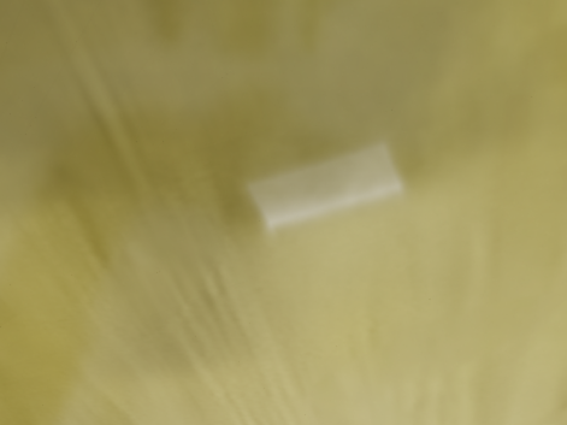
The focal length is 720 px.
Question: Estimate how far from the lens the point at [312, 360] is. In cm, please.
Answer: It's 20.2 centimetres away.

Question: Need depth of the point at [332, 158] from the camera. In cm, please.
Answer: It's about 14.7 centimetres away.

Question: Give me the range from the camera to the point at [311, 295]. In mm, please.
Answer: About 180 millimetres.

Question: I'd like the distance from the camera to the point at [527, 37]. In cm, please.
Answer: Looks like 12.8 centimetres.

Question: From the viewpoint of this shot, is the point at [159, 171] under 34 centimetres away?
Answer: yes

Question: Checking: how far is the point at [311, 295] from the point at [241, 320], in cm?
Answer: Somewhere around 2.1 centimetres.

